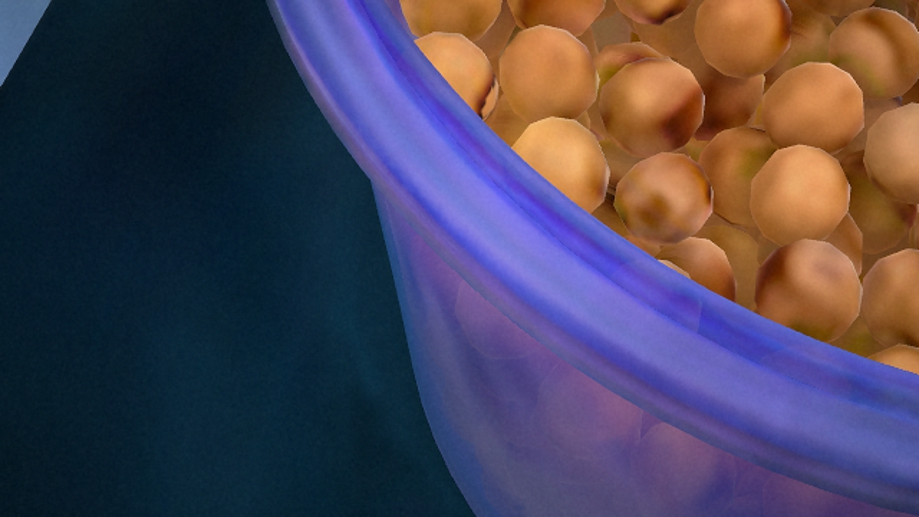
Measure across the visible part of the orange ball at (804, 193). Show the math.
Real size ≈ 1.7 cm
Endpoints: (749, 201), (849, 187)
Size in the image = √((849 − 749)² + (201 − 187)²) = 101 px
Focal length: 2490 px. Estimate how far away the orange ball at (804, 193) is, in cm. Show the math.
Distance from the camera = focal length × real size ÷ size in the image = 2490 × 1.7 ÷ 101 = 41.9 cm
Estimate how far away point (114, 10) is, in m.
0.517
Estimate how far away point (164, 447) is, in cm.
47.2
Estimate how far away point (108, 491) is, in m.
0.468
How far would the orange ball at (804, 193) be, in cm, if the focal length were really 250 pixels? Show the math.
Distance from the camera = focal length × real size ÷ size in the image = 250 × 1.7 ÷ 101 = 4.2 cm
